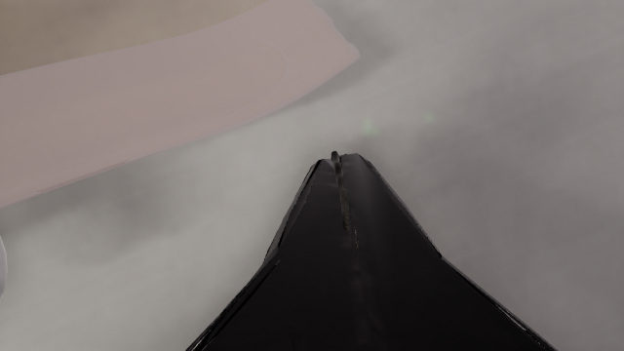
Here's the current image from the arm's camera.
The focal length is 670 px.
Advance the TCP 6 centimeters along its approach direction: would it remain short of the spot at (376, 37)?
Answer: No.
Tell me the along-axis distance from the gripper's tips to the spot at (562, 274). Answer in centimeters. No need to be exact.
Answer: About 1 centimeter.
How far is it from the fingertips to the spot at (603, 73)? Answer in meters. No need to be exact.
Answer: Something like 0.06 meters.
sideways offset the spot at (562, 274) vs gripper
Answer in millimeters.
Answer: About 38 millimeters to the right.
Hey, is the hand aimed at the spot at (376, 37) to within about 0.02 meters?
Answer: Yes.
